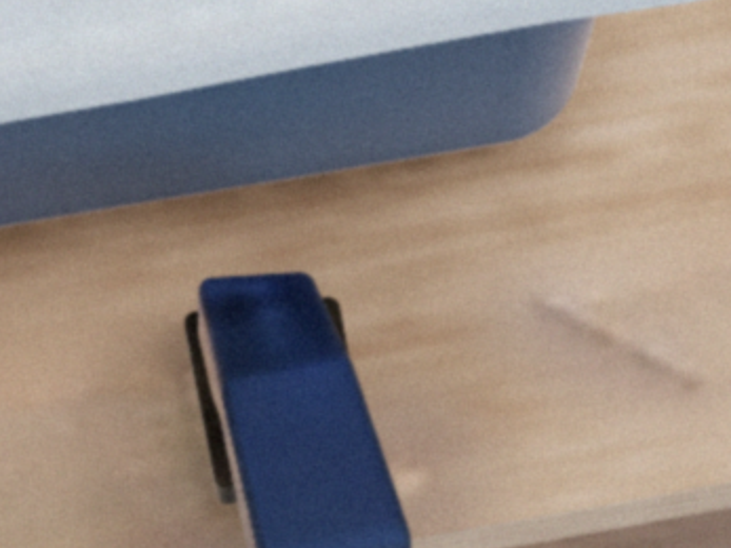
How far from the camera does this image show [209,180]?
10.38 inches

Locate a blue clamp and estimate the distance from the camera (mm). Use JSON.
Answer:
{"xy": [314, 403], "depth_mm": 218}

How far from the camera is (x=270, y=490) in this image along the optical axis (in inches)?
8.31

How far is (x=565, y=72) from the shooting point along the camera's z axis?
10.21 inches

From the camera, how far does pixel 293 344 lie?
22.6cm

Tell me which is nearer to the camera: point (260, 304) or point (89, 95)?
point (89, 95)

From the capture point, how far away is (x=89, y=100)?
193 mm

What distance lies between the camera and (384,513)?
20.9 centimetres

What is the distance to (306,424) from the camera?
0.216m

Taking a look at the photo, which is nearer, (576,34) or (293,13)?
(293,13)

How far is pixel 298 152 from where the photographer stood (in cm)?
26.0

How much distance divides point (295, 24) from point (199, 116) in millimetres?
53

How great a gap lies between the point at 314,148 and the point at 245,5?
2.79 inches

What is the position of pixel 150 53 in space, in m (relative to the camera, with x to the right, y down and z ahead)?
(-0.021, -0.022, 0.189)

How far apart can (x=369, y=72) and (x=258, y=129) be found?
1.9 centimetres

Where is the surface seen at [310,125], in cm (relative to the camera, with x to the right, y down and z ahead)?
(-0.7, -1.9, 25.2)

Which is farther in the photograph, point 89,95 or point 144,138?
point 144,138
